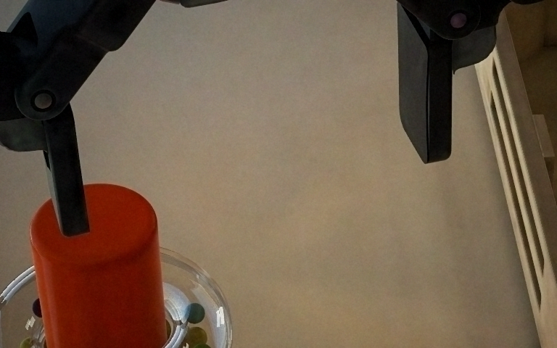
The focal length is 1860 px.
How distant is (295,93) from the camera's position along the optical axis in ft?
3.110

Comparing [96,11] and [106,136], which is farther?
[106,136]

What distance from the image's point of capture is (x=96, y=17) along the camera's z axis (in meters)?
0.410

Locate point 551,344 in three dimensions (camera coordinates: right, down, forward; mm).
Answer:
(113, 71, 773)

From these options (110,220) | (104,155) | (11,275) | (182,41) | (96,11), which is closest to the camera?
(96,11)

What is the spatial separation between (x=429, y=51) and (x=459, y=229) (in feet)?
1.384

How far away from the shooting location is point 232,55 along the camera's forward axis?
3.198ft

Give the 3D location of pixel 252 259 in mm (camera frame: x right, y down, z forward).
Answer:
(-12, 39, 851)

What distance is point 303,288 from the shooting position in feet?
2.740

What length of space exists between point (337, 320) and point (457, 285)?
0.058 m

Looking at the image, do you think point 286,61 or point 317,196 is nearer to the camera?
point 317,196

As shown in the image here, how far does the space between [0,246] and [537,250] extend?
248 mm

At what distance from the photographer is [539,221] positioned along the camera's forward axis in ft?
2.577

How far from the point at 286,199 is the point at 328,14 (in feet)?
0.508

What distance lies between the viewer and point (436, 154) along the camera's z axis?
468 millimetres

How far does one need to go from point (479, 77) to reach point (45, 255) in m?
0.418

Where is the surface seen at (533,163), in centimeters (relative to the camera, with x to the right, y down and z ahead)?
(11.1, -0.5, 81.5)

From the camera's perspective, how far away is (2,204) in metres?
0.886

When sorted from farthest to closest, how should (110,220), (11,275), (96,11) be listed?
1. (11,275)
2. (110,220)
3. (96,11)

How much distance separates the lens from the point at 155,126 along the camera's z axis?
930mm

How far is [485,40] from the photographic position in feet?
1.493

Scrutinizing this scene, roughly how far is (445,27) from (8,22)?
0.594 metres

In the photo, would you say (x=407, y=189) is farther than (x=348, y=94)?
No
